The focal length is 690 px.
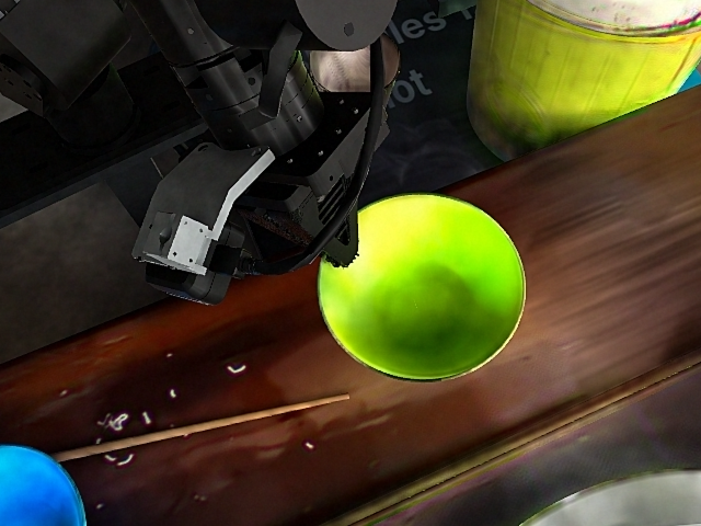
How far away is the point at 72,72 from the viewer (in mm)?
433

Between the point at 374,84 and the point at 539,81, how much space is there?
0.324 meters

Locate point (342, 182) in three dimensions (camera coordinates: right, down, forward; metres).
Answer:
(-0.005, -0.046, 0.393)

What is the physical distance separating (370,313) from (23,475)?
24.8 cm

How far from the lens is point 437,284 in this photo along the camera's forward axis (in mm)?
447

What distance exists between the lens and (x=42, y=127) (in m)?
0.550

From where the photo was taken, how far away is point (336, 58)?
74.3 cm

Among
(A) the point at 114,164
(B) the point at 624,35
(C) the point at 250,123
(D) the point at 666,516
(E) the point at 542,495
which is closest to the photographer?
(C) the point at 250,123

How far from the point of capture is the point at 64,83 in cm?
43.1

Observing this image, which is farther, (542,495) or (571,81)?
(571,81)

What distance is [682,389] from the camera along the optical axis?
1.532 ft

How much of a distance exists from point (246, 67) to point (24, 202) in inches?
11.96

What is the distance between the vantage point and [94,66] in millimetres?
447

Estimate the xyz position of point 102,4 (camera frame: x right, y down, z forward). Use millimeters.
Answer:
(-155, -161, 436)

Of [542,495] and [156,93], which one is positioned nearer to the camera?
[542,495]

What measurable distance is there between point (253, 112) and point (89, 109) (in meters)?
0.228

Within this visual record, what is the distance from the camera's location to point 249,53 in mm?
318
